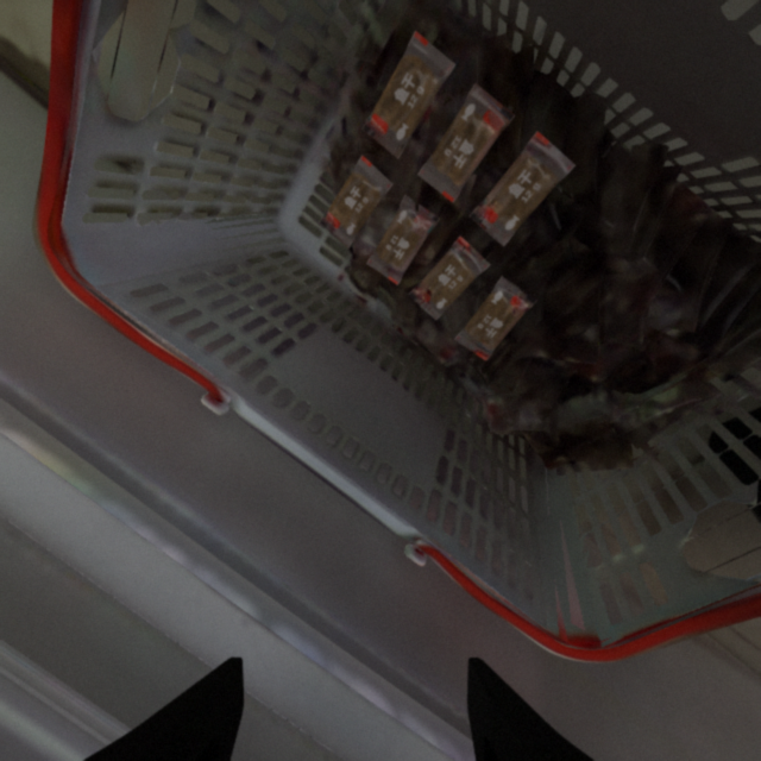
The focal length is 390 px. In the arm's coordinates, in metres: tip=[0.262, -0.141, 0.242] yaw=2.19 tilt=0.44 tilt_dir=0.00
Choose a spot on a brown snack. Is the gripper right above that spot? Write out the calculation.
Brown snack: pixel (480, 326)
Going straight down, the gripper lands at: (461, 319)
Offset right in the picture ≈ 0.019 m
Offset up in the picture ≈ 0.000 m
Picture right, in the arm's axes = (cos(yaw), sin(yaw)) = (cos(2.19), sin(2.19)) = (-0.580, 0.814)
Picture up, in the arm's axes = (-sin(yaw), cos(yaw)) = (-0.814, -0.580)
Move = offset right × picture right + offset up × picture up = 0.019 × (-0.580, 0.814) + 0.000 × (-0.814, -0.580) = (-0.011, 0.015) m
New position = tip + move = (0.262, -0.141) + (-0.011, 0.015) = (0.251, -0.126) m
Distance to move = √((-0.011)² + 0.015²) = 0.019 m
Lined up (within 0.02 m)? 0.019 < 0.02, so yes
